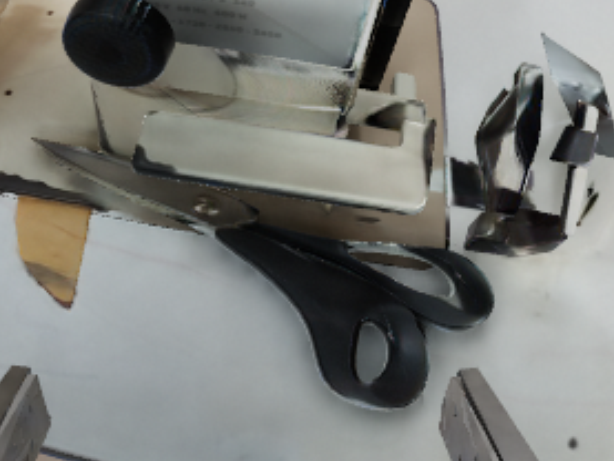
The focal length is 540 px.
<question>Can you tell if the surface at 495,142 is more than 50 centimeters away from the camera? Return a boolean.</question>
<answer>False</answer>
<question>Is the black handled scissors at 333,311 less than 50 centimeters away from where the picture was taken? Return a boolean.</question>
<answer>True</answer>
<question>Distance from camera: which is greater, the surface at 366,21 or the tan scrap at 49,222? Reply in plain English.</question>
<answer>Comparing how far the surface at 366,21 and the tan scrap at 49,222 are from the camera, the farther is the tan scrap at 49,222.</answer>
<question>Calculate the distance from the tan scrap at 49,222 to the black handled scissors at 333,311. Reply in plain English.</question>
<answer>The vector from the tan scrap at 49,222 to the black handled scissors at 333,311 has a length of 12.5 centimeters.</answer>
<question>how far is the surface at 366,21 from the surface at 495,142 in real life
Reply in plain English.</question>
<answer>The surface at 495,142 and the surface at 366,21 sit about 9.4 centimeters from each other.</answer>
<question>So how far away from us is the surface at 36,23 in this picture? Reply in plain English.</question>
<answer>From where the picture was taken, the surface at 36,23 is about 25.6 centimeters away.</answer>
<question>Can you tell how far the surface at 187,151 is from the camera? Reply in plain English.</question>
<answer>Along the camera's viewing axis, the surface at 187,151 is 17.8 centimeters out.</answer>
